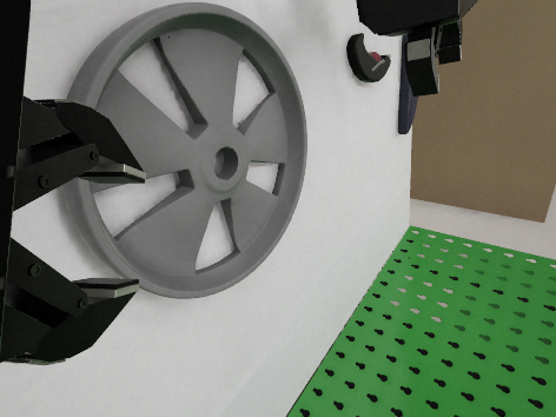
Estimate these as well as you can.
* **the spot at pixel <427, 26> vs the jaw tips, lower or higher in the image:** higher
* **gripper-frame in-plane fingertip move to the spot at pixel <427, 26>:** right: 19.8 cm, up: 18.7 cm
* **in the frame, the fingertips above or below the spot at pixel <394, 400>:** above
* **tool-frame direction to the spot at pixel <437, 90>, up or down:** up
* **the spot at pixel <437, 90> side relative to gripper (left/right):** right
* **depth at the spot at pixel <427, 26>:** 29.7 cm
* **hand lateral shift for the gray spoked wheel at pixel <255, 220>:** right: 1.8 cm
